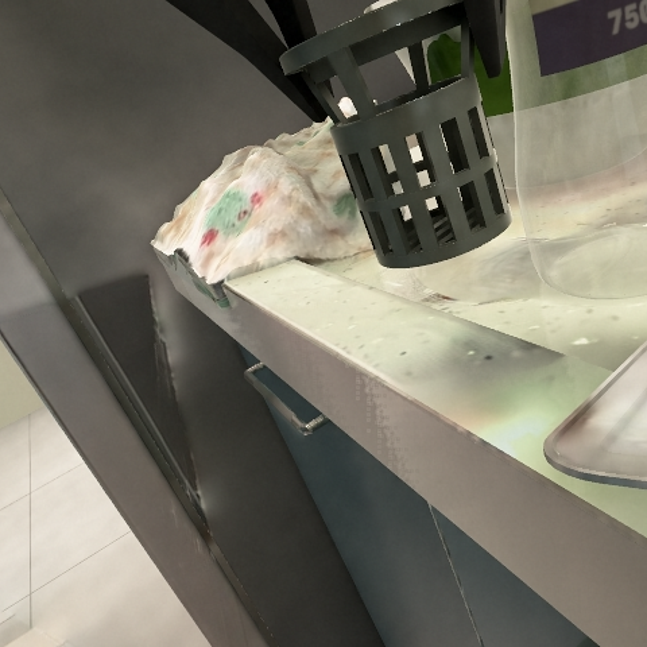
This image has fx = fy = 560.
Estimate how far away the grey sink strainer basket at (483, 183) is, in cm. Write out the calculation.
Real size ~ 6.8 cm
Edge pixels: (364, 15), (466, 253)
Size in the image = sqrt((466 - 364)**2 + (253 - 15)**2) = 259 px
Depth = focal length * real size / size in the image = 560 * 6.8 / 259 = 14.7 cm
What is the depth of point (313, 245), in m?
0.375
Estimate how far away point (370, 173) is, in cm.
16.2
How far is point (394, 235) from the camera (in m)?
0.169
